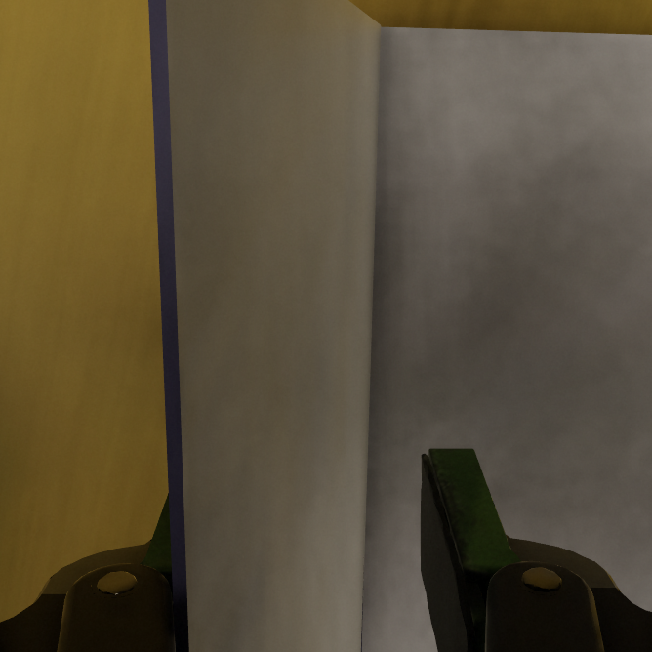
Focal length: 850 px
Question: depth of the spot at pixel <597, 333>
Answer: Roughly 10 inches from the viewpoint.

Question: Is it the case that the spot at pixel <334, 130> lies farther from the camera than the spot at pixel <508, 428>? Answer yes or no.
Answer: No

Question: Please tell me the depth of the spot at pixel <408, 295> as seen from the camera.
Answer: 9 inches.

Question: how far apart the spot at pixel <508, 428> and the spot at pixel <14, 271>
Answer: Looks like 6 inches.

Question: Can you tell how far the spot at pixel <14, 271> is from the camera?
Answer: 9 inches.

